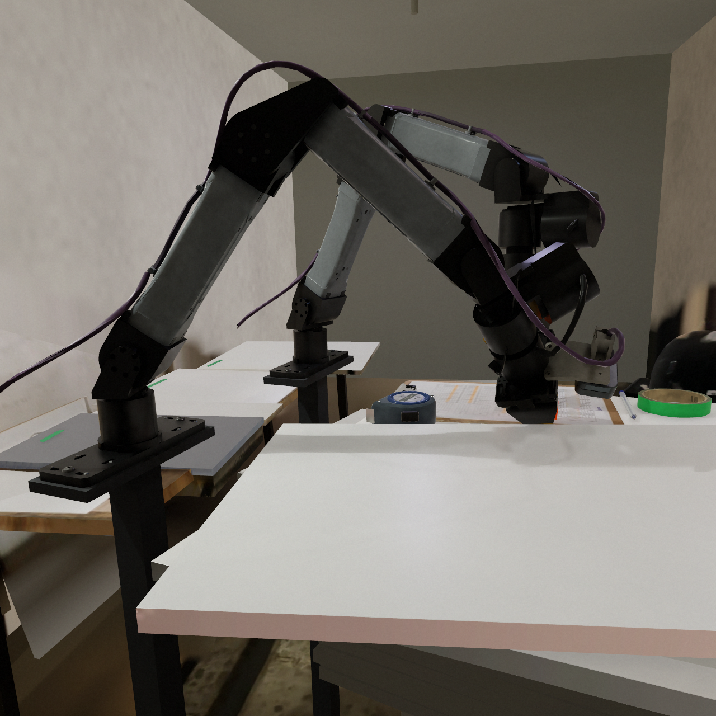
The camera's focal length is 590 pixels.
Query: what is distance of the point at (611, 513) to the camera
Measure in metres. Use a full sentence.
Result: The range from the camera to the point at (611, 513) is 0.473 m.
Query: Find the depth of the green tape roll at (700, 403). Measure in metres. Use a full sentence.
Result: The range from the camera to the green tape roll at (700, 403) is 0.777 m.
Query: Distance from the point at (571, 503) to the point at (517, 526) in metres? Use a full sentence.
Result: The direct distance between the point at (517, 526) and the point at (571, 503) works out to 0.066 m.
Query: Range to the white board at (498, 524) in metres? Use a full sentence.
Result: From the viewpoint of this photo, the white board at (498, 524) is 0.461 m away.
Query: Depth comparison between the point at (453, 166) and the point at (571, 503): which is farther? Use a full sentence.
Result: Given the point at (453, 166) and the point at (571, 503), the farther one from the lens is the point at (453, 166).
Query: I want to know how far the point at (319, 255) is from the camera. Measure in metres. Use a full sentence.
Result: The z-distance from the camera to the point at (319, 255) is 1.016 m.
